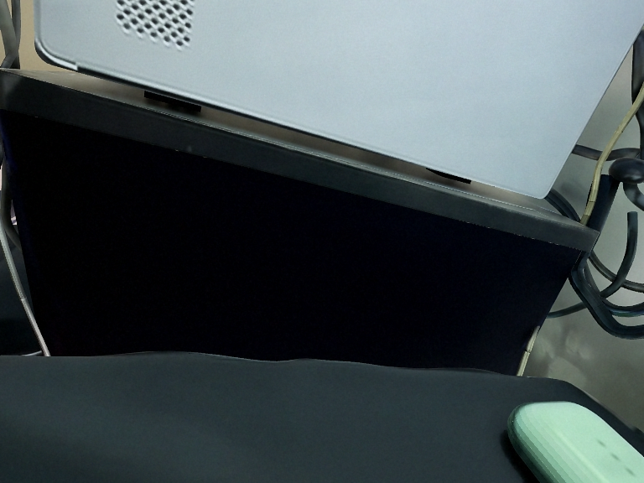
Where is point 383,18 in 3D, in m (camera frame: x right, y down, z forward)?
(0.026, -0.095, 0.142)

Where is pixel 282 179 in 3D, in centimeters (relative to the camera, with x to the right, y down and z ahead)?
(-1.9, -2.9, 15.7)

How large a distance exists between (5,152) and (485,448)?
0.221 m

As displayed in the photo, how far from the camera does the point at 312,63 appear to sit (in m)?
0.142

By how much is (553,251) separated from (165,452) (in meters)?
0.237

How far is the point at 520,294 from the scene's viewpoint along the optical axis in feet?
0.751

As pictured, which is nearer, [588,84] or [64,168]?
[64,168]

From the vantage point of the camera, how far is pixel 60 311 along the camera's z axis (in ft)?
0.531

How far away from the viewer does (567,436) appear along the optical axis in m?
0.120

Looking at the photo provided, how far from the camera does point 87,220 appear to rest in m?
0.146

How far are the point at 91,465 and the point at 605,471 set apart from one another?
0.157 metres

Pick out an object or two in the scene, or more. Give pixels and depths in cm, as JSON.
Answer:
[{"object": "cream cable", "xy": [597, 175], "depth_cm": 22.4}]

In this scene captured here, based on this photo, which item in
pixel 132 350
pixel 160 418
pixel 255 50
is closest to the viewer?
pixel 160 418

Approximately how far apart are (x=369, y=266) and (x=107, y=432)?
0.136 m

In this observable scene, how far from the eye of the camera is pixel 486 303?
22.5 cm

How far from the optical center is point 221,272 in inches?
6.76

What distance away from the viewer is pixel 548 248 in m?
0.215

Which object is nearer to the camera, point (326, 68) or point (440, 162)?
point (326, 68)
